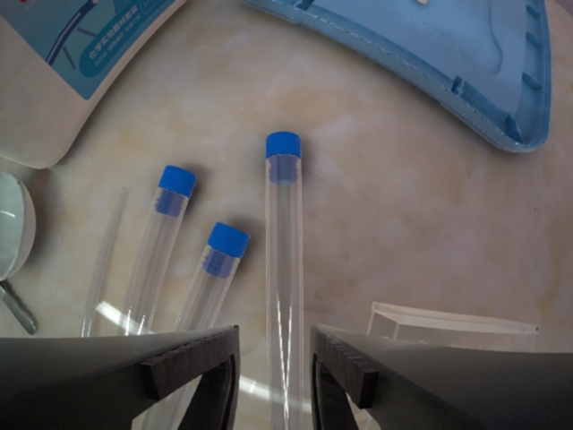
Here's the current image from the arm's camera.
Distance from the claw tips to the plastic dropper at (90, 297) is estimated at 96 mm.
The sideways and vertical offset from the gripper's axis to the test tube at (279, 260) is 1 mm to the right and 22 mm up.
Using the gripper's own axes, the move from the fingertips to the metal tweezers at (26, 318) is 153 mm to the left, 23 mm down and 26 mm forward.
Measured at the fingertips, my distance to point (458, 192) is 117 mm.
